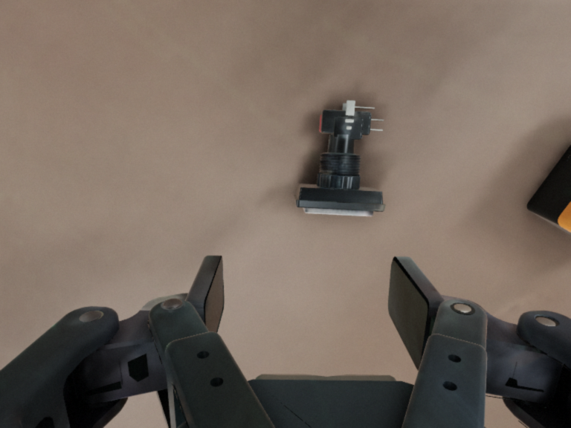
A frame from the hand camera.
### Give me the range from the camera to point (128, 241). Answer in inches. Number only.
10.7

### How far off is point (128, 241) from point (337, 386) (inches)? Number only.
8.8

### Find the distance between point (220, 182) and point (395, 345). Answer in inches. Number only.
6.8

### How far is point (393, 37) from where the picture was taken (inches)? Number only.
9.4

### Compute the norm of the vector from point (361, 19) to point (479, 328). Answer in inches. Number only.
7.7

